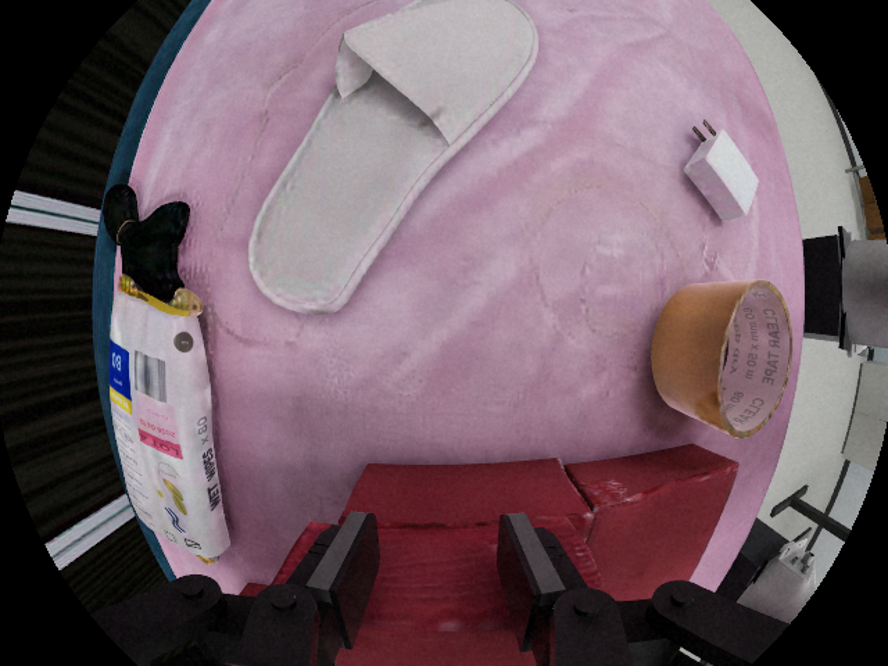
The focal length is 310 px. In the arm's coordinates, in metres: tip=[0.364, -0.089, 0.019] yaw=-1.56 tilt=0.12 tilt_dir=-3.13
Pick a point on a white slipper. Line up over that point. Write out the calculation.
White slipper: pixel (322, 247)
Going straight down, the gripper lands at: (440, 431)
Offset right in the image ≈ -0.063 m
Offset up in the image ≈ 0.102 m
Image right, in the arm's axes = (cos(yaw), sin(yaw)) = (cos(-1.56), sin(-1.56)) = (0.011, -1.000)
Image up, in the arm's axes = (-sin(yaw), cos(yaw)) = (1.000, 0.011)
Move = offset right · image right + offset up · image up = -0.063 · (0.011, -1.000) + 0.102 · (1.000, 0.011) = (0.101, 0.064) m
Goal = tip + move = (0.364, -0.089) + (0.101, 0.064) = (0.465, -0.025) m
Length of the move = √(0.101² + 0.064²) = 0.120 m
Lined up already (within 0.02 m)? 0.120 ≥ 0.02, so no
